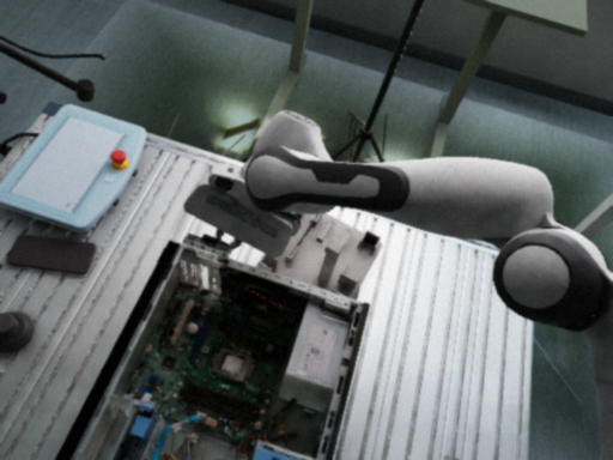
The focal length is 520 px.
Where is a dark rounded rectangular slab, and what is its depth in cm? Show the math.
Pixel: (22, 252)
Opposite edges: (12, 248), (92, 259)
Span in pixels = √((92 − 12)² + (259 − 248)²) = 81 px
Physical span ≈ 15.4 cm
Depth = focal length × physical span ÷ span in pixels = 520 × 15.4 ÷ 81 = 98.9 cm
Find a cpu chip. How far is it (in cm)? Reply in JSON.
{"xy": [235, 364], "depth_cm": 94.3}
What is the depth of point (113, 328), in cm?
97.1
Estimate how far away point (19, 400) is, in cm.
88.4
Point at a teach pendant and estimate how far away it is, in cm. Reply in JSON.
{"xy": [80, 144], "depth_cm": 112.8}
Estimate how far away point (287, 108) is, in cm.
253.3
